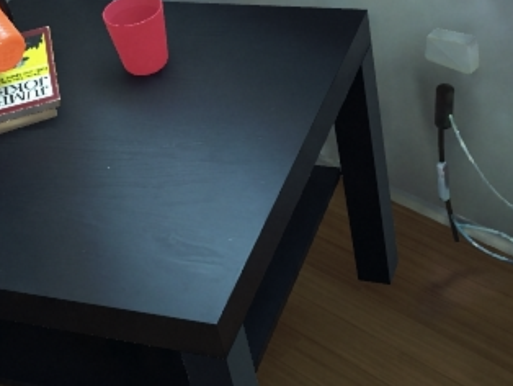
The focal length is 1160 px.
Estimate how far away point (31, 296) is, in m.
1.198
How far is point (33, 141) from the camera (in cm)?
140.6
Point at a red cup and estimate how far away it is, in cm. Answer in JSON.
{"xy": [146, 17], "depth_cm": 147.9}
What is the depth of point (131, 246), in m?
1.222
